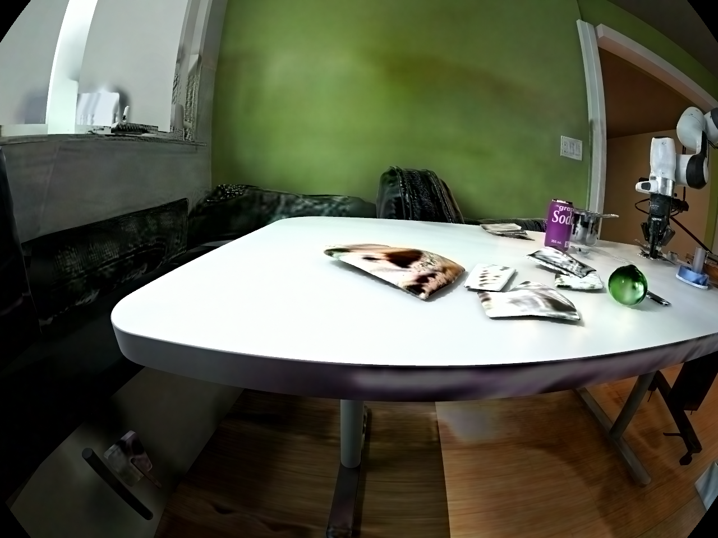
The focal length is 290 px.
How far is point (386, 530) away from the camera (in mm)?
573

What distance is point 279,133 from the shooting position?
1417 mm

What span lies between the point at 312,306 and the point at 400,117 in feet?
4.49

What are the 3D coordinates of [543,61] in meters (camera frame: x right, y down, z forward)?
(1.078, -1.209, 1.160)

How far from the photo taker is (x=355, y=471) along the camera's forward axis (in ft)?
2.47

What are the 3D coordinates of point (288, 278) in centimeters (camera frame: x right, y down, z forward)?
(-8.8, 1.2, 35.6)

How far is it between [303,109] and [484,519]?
1.89 metres

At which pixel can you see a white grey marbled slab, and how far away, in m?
(505, 302), 0.277 m

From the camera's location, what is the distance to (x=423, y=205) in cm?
107.2

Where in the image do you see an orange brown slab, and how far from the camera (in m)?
[416, 274], 0.331 m

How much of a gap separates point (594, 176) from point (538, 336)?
1720mm

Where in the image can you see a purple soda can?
[561, 213]

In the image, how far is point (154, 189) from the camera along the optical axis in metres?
1.06

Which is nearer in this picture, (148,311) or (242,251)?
(148,311)

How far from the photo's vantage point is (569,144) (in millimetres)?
1276

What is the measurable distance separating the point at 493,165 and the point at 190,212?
1.63 meters

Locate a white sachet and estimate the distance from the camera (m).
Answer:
(477,281), 0.350 m

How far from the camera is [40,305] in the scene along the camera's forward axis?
0.42 m

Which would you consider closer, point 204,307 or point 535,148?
point 204,307

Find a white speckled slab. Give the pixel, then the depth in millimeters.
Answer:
(569,282), 346 millimeters

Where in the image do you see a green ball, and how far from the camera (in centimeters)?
[626, 291], 26.9 centimeters

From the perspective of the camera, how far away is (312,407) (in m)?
1.07

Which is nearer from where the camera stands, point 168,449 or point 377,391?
point 377,391
